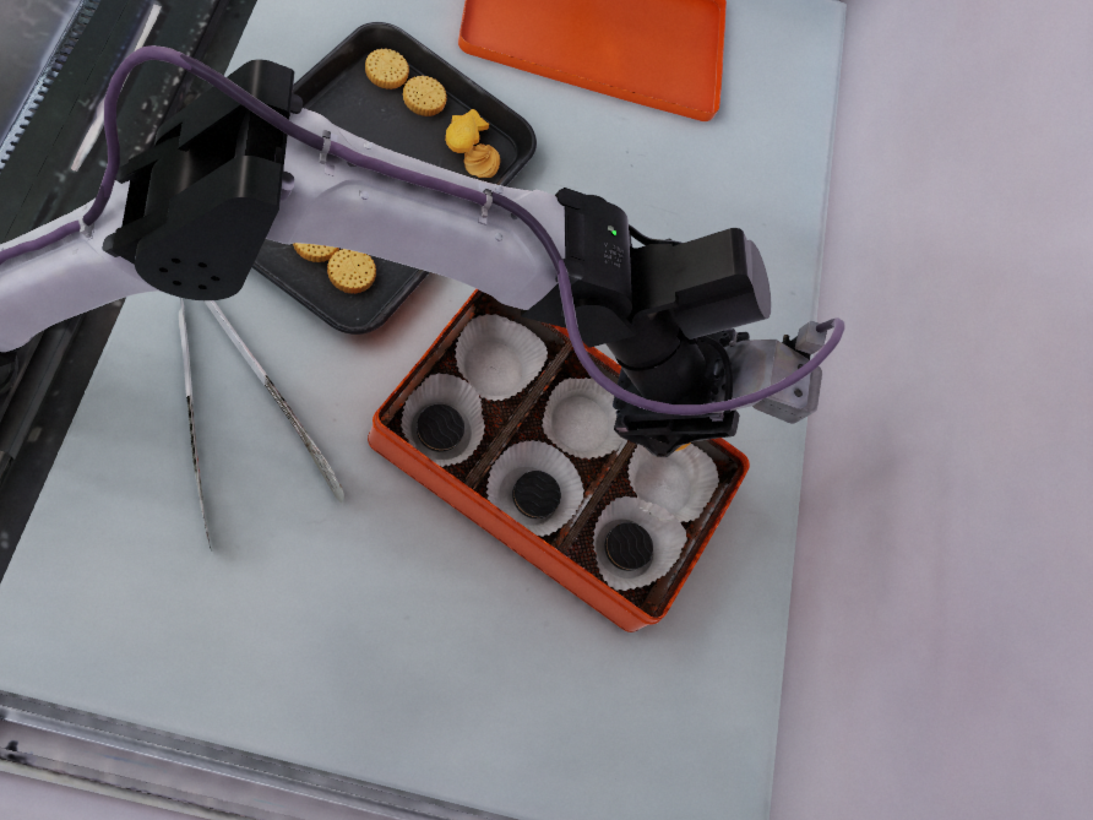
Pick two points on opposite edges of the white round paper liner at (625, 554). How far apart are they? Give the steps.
Real size ~ 9.2 cm
Opposite edges: (606, 580), (661, 507)
Apparent size = sqrt((661 - 606)**2 + (580 - 507)**2) = 91 px
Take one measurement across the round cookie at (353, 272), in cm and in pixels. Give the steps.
Real size ~ 4.8 cm
Opposite edges: (327, 266), (374, 277)
Apparent size = sqrt((374 - 327)**2 + (277 - 266)**2) = 48 px
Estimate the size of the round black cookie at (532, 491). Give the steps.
Real size ~ 4.6 cm
Opposite edges: (519, 478), (553, 512)
Apparent size = sqrt((553 - 519)**2 + (512 - 478)**2) = 48 px
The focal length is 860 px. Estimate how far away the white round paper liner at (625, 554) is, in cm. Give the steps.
Distance = focal length * real size / apparent size = 860 * 9.2 / 91 = 86.9 cm
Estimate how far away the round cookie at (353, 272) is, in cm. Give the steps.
Distance = focal length * real size / apparent size = 860 * 4.8 / 48 = 86.0 cm
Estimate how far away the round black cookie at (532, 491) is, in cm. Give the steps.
Distance = focal length * real size / apparent size = 860 * 4.6 / 48 = 82.4 cm
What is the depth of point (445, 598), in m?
0.792
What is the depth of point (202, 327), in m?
0.829
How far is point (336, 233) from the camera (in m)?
0.503
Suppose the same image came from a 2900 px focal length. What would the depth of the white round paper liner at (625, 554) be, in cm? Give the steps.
Distance = focal length * real size / apparent size = 2900 * 9.2 / 91 = 293.2 cm
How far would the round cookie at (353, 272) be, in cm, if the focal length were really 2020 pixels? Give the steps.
Distance = focal length * real size / apparent size = 2020 * 4.8 / 48 = 202.0 cm
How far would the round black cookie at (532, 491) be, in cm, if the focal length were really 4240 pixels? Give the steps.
Distance = focal length * real size / apparent size = 4240 * 4.6 / 48 = 406.3 cm
